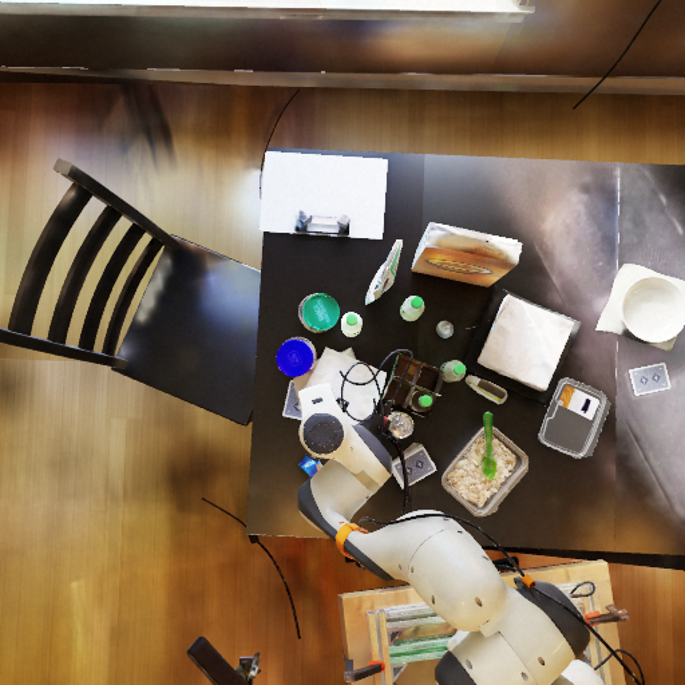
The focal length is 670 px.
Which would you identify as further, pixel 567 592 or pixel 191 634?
pixel 191 634

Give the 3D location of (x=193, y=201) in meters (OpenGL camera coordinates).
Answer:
(-0.536, 0.507, -2.410)

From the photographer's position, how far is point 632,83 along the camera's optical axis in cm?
235.3

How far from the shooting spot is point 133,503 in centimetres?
232.2

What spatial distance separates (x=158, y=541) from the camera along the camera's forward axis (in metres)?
2.311

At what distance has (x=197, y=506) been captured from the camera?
2320mm

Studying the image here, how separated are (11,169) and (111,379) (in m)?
0.851

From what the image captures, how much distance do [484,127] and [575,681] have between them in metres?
1.885

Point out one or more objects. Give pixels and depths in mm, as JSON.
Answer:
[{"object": "chair", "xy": [193, 347], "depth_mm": 1897}, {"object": "clear plastic container", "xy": [570, 406], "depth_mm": 1600}, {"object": "orange cereal box", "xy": [435, 252], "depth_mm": 1390}, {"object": "white bowl", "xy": [644, 304], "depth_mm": 1615}]

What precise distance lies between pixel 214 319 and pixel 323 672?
1.274m

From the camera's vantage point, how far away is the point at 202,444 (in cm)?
233.8

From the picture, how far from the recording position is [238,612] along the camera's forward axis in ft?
7.513

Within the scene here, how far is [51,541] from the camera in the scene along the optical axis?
2.313 m

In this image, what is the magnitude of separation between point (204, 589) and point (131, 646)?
309 millimetres

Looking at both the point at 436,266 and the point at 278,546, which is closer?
the point at 436,266

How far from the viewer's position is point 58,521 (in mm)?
2319

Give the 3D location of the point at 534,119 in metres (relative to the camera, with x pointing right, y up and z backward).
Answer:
(0.695, 0.806, -2.428)

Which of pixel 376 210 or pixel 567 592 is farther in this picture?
pixel 376 210
